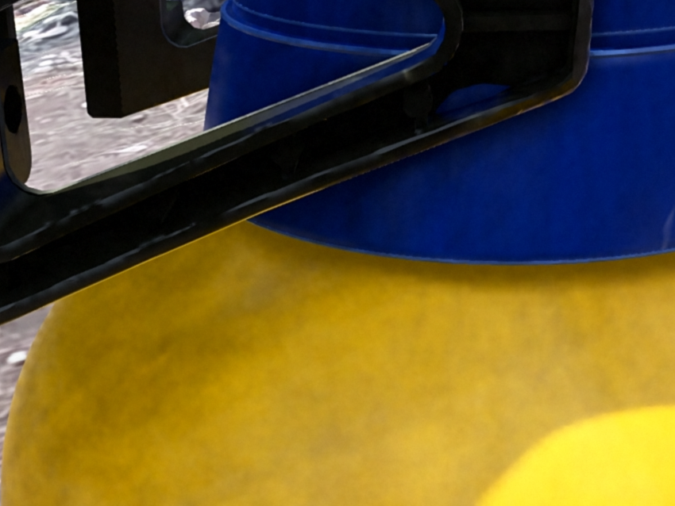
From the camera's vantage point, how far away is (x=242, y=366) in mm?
120

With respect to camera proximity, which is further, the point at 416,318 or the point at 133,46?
the point at 133,46

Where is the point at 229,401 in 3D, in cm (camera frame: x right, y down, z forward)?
(-1.1, 1.5, 11.8)

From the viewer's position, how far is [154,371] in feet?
0.411

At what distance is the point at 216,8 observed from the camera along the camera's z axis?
135.6 centimetres

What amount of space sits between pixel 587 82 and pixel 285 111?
0.099 ft

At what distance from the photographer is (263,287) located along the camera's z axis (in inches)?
4.96

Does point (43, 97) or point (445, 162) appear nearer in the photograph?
point (445, 162)

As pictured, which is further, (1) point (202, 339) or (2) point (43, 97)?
(2) point (43, 97)

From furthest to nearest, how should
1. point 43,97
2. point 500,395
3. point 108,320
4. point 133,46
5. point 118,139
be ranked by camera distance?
point 43,97 → point 118,139 → point 133,46 → point 108,320 → point 500,395

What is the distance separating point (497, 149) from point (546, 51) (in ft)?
0.035

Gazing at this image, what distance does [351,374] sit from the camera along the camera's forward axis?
0.376ft

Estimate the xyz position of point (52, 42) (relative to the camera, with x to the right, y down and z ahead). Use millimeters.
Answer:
(-330, -244, 1347)

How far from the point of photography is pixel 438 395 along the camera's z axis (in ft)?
0.366

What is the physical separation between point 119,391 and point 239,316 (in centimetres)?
1.6

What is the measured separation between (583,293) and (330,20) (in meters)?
0.039

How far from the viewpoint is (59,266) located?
114mm

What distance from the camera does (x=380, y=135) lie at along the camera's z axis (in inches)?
4.53

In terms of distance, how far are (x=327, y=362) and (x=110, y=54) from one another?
9.3 cm

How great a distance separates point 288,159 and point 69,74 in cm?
105.8

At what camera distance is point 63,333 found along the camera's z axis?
0.143m

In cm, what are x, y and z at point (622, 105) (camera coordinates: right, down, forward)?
(2.9, -1.5, 11.4)

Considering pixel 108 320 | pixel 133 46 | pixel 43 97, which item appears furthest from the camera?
pixel 43 97
